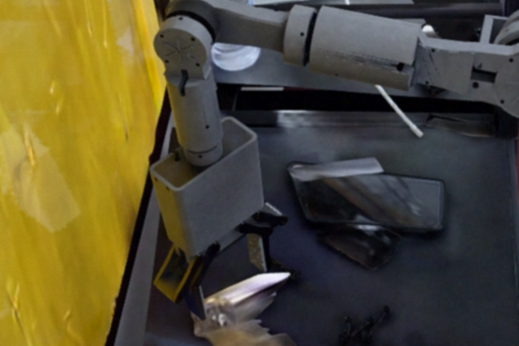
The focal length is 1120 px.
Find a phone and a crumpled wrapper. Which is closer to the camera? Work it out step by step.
Phone: pixel (417, 197), depth ≈ 128.2 cm
Crumpled wrapper: pixel (243, 336), depth ≈ 115.3 cm
Comparison: 115.3 < 128.2
Answer: crumpled wrapper
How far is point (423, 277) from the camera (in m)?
1.216
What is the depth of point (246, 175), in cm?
104.9
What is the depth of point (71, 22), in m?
1.066
